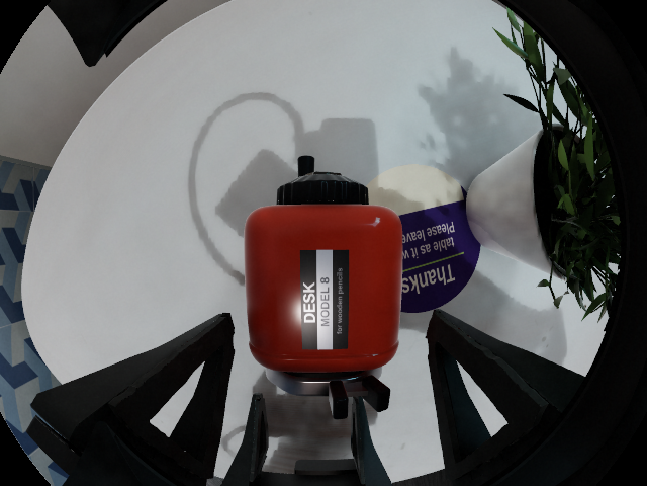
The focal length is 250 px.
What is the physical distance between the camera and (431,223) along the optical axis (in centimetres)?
19.9

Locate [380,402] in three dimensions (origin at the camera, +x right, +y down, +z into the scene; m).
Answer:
(0.021, 0.057, 0.076)

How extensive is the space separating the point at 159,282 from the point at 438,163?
0.273 m

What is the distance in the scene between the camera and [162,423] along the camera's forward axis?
0.660 ft

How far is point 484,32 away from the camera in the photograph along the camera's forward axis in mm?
192

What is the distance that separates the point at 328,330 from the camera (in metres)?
0.083

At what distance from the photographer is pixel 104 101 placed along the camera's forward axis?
0.610 feet

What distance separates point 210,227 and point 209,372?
0.139 meters

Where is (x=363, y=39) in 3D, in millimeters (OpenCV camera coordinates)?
(40, -202, 191)

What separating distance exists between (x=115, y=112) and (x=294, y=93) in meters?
0.210

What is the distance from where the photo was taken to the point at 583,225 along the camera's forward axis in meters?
0.066

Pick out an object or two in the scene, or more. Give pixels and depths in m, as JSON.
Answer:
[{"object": "red pencil sharpener", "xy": [334, 233], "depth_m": 0.082}, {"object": "green plant", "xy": [558, 192], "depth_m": 0.104}]

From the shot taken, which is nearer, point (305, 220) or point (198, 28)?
point (305, 220)

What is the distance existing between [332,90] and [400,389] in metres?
0.281

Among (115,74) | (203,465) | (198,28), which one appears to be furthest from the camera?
(115,74)

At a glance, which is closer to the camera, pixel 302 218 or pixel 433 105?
pixel 302 218

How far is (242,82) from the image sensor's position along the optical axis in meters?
0.191

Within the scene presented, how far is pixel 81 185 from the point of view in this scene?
0.621 ft
